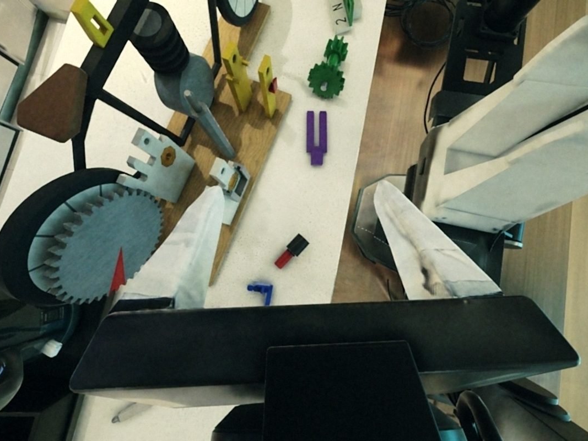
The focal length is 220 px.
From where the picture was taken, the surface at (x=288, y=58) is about four hundred nineteen millimetres away.
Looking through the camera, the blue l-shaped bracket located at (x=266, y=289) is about three hundred fifty-three millimetres away.
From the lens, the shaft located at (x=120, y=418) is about three hundred thirty-five millimetres away.
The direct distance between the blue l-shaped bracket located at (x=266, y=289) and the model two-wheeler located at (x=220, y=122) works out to three hundred five millimetres.
